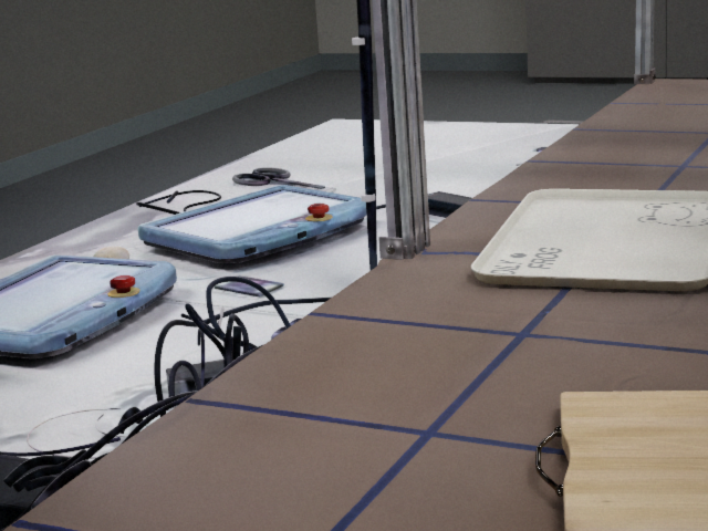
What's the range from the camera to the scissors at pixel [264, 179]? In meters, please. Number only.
2.32
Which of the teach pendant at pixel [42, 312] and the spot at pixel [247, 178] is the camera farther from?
spot at pixel [247, 178]
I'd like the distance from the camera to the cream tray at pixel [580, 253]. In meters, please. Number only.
1.51
